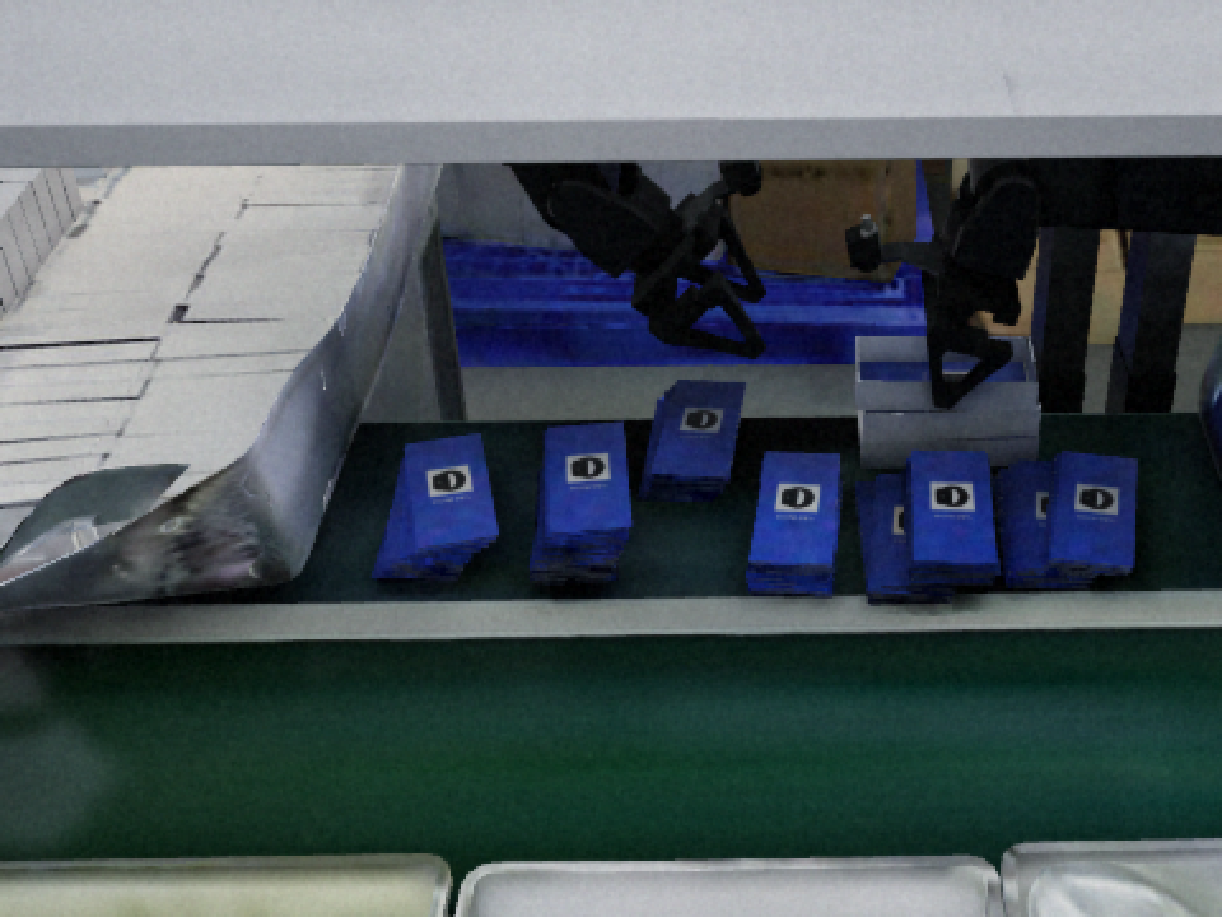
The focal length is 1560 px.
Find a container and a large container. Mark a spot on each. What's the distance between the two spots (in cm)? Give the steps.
Container: at (187, 281), depth ~ 136.8 cm
Large container: at (194, 531), depth ~ 111.4 cm
Offset in the image plane ~ 23.4 cm
Depth offset = 136.8 - 111.4 = 25.4 cm
Straight-line distance = sqrt(offset in the image plane**2 + depth offset**2) = sqrt(23.4**2 + 25.4**2) = 34.5 cm
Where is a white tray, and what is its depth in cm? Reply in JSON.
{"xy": [892, 345], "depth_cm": 128.9}
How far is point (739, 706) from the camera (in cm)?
105.7
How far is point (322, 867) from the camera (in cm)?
86.7
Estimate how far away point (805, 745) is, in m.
1.029
